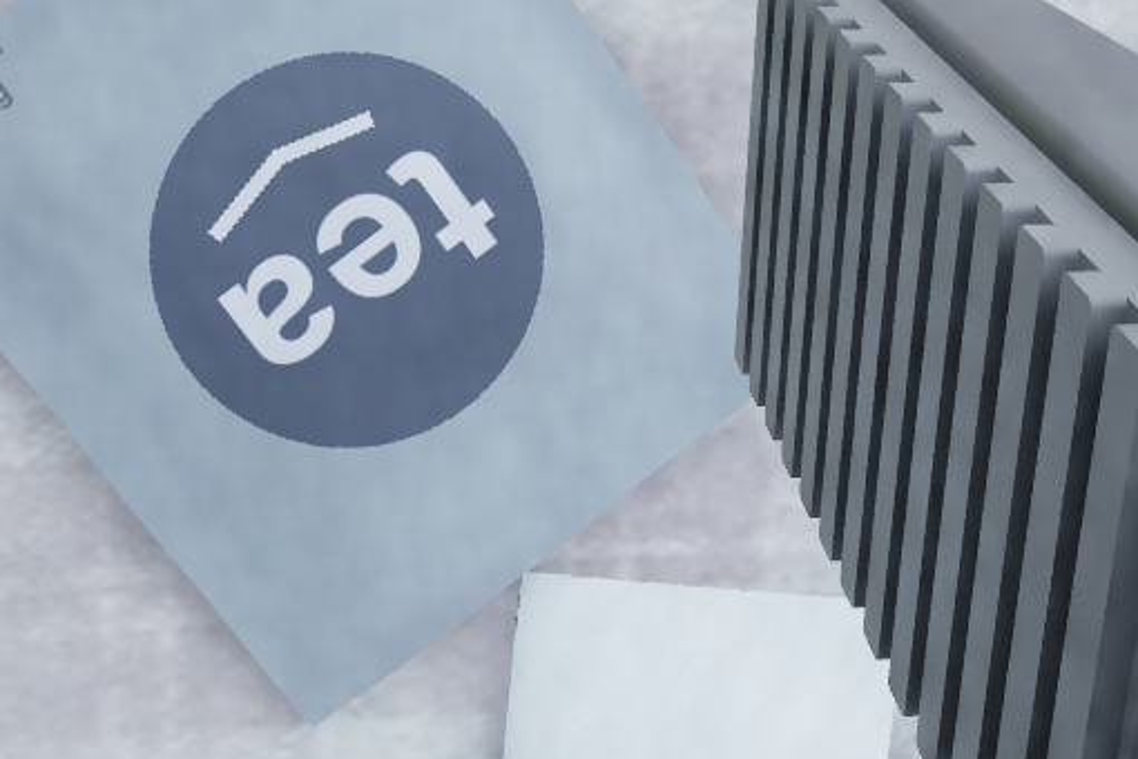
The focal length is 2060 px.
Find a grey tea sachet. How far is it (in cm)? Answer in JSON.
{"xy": [429, 219], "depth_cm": 20.4}
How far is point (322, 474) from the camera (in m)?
0.208
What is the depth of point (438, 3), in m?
0.201
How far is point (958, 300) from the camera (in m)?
0.071
